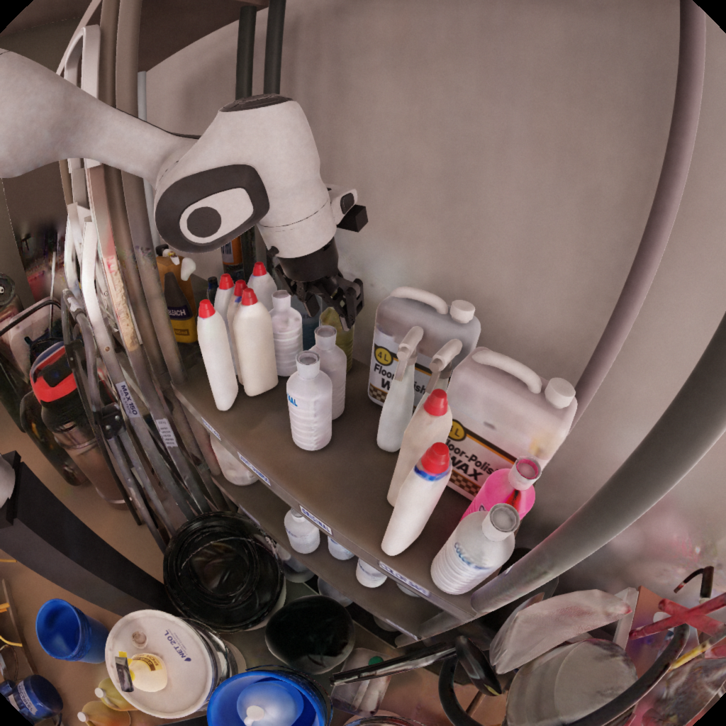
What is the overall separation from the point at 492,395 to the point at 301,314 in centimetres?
53.8

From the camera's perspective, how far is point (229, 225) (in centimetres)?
27.6

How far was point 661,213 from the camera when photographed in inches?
12.37

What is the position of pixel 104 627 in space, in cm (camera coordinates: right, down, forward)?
(-111.1, 113.6, 82.2)

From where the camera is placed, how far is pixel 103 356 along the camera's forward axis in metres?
0.618

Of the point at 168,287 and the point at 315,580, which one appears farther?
the point at 315,580

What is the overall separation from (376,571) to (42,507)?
78.5 centimetres

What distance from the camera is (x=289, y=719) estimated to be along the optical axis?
461 millimetres

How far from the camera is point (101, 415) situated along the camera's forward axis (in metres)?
0.609

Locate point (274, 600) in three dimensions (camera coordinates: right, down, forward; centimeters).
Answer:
(-28.5, 75.9, 87.2)

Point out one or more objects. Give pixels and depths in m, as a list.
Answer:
- white ribbed bottle (313, 436): 0.642 m
- step ladder (88, 232): 0.491 m

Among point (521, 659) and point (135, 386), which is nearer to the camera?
point (521, 659)

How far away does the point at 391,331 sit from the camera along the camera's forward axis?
64.2 cm

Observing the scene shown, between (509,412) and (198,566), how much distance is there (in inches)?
45.64

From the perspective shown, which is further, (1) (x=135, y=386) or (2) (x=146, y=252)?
(1) (x=135, y=386)

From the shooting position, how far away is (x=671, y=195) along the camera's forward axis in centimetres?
29.0

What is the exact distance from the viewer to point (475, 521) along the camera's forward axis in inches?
15.58

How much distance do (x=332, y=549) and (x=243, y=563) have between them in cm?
46.8
